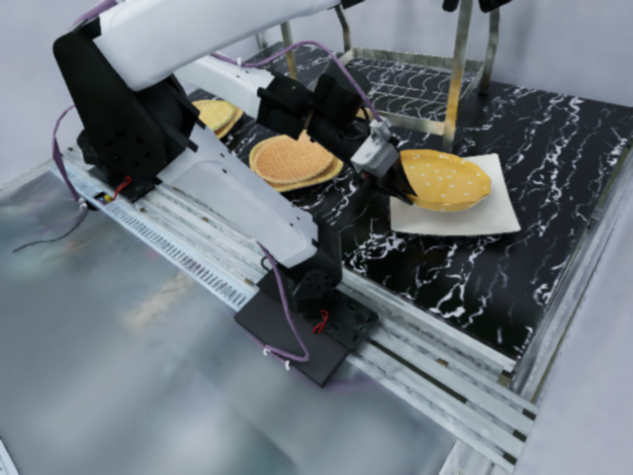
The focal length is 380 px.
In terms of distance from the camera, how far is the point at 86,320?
65.5 cm

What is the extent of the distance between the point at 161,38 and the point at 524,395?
0.579 meters

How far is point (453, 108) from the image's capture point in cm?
73.4

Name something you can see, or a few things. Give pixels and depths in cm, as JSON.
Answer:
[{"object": "metal dish rack", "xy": [412, 122], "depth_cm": 79.6}]

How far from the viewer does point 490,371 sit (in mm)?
530

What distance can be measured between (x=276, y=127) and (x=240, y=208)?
22.6 centimetres

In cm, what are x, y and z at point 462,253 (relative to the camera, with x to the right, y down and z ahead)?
(24.6, 2.8, 63.8)

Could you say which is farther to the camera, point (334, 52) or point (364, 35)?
point (334, 52)

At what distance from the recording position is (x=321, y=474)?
0.451 m

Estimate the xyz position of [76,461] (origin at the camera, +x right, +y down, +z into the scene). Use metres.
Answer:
(-0.317, 0.296, 0.499)

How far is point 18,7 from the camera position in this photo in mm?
881

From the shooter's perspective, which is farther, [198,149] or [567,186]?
[567,186]

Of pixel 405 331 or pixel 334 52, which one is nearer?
pixel 405 331

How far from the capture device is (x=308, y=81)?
1137mm

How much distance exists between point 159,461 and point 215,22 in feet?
1.666

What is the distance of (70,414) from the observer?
545mm

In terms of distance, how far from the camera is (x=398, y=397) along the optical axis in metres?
0.498

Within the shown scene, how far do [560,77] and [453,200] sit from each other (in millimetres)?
522
